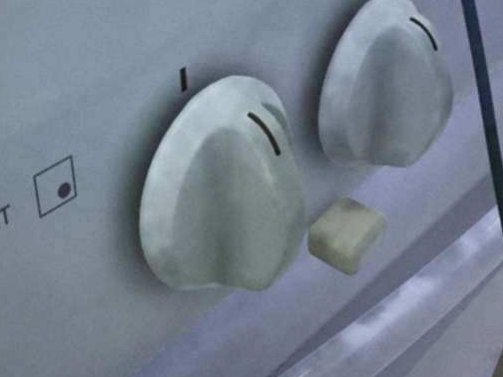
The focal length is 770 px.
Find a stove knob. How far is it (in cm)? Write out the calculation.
Location: (367, 119)
Edge pixels: (325, 77), (451, 80)
Size in the image = √((451 - 325)² + (80 - 77)²) = 126 px
Real size ≈ 3.8 cm
Distance from the camera = focal length · real size / size in the image = 770 · 3.8 / 126 = 23.2 cm
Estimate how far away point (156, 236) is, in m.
0.18
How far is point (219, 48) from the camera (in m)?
0.19
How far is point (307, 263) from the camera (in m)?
0.31
